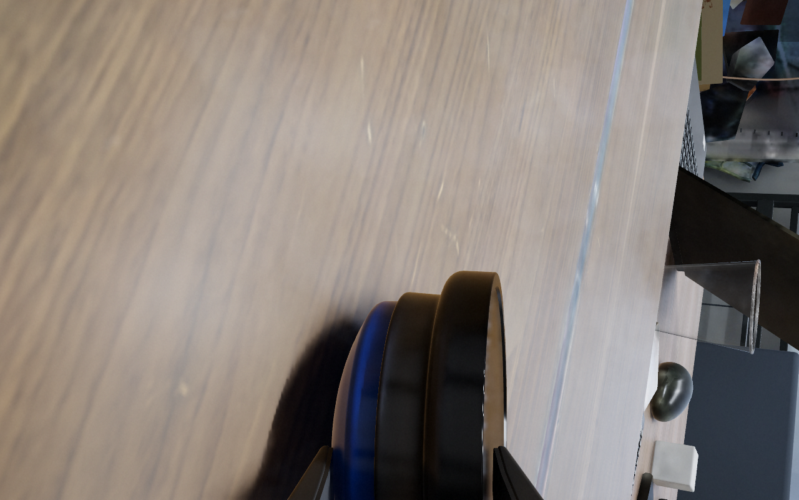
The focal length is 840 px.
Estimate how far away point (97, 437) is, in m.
0.149
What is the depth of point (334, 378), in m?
0.223
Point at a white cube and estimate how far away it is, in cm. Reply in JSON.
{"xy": [672, 474], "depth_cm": 106.2}
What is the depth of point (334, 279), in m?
0.220
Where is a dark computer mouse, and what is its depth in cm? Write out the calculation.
Position in the image: (681, 389)
Edges: (667, 421), (678, 363)
Size in the image = √((678 - 667)² + (421 - 363)²) = 59 px
Actual size ≈ 7.5 cm
Depth = focal length · actual size / size in the image = 840 · 7.5 / 59 = 106.8 cm
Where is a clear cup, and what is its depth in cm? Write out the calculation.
Position in the image: (716, 305)
Edges: (704, 341), (715, 263)
Size in the image = √((715 - 704)² + (341 - 263)²) = 79 px
Actual size ≈ 7.7 cm
Depth = focal length · actual size / size in the image = 840 · 7.7 / 79 = 81.9 cm
